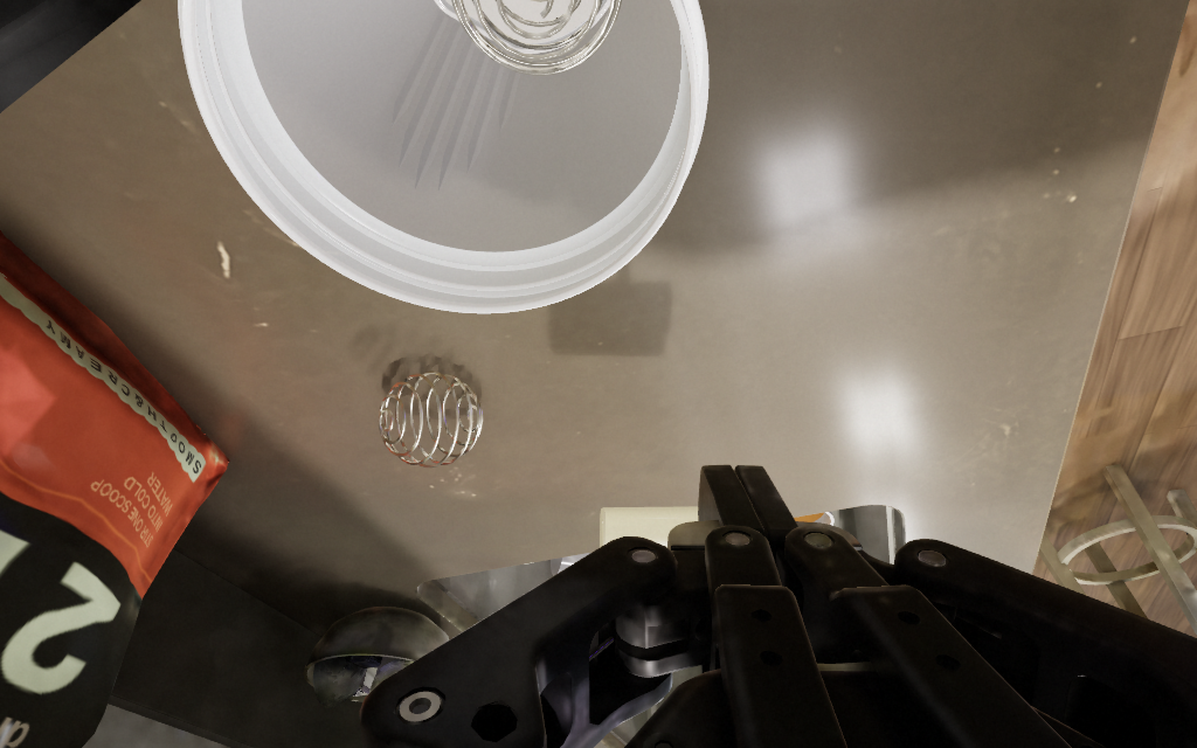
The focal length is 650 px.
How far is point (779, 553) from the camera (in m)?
0.128
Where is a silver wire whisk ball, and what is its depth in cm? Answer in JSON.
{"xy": [443, 410], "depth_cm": 36.5}
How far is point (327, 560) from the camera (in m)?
0.507
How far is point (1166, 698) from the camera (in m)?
0.085
